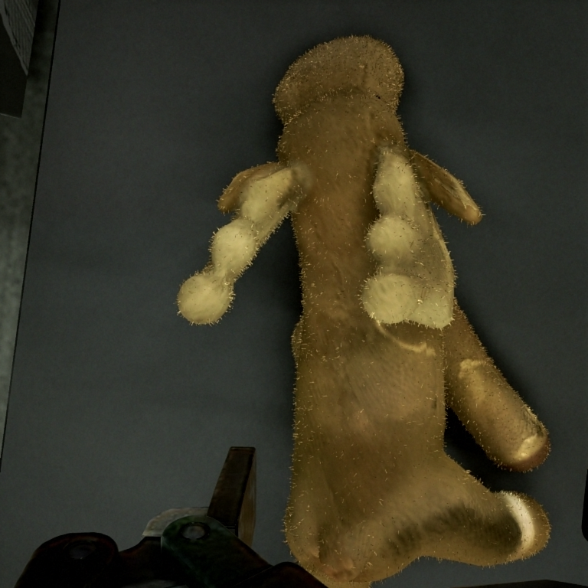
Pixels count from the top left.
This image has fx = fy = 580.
Determine the distance from point <170, 414> to the brown plush toy seen at <345, 155>. [inches] about 6 inches
What is the distance between the camera and point <313, 233>? [inches] about 8 inches
Could you estimate how far the brown plush toy seen at <345, 155> is from the camera? [inches] about 7 inches
Which sits closer to the camera, point <0, 252> or point <20, 351>, in this frame? point <20, 351>
